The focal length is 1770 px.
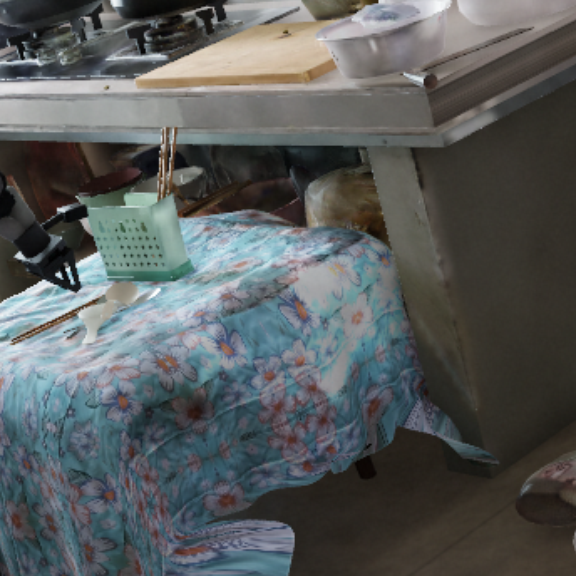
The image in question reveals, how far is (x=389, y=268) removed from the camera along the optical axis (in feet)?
10.115

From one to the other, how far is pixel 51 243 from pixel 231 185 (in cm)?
68.4

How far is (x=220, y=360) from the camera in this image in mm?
2841

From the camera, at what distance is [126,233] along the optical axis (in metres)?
3.155

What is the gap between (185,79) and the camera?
319.0 centimetres

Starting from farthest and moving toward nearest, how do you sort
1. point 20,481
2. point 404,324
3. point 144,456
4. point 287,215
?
point 287,215 → point 404,324 → point 20,481 → point 144,456

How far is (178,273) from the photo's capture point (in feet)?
10.264

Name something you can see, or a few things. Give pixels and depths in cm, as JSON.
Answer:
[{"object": "enamel basin", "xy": [370, 49], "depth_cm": 284.5}, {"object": "wooden cutting board", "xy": [216, 61], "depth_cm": 325.1}]

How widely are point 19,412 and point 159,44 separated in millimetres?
965

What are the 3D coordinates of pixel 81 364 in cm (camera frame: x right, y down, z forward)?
(-33.3, 12.3, 285.2)

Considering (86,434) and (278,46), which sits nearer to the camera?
(86,434)

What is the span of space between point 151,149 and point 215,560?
1468 millimetres

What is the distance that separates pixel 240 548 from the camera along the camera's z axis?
9.116ft

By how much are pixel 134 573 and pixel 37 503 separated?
0.231m

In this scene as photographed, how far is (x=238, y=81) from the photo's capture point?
308.8 cm

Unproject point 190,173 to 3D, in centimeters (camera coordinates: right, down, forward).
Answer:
(-21.1, -24.7, 381.5)

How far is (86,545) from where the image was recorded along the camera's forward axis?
9.249ft
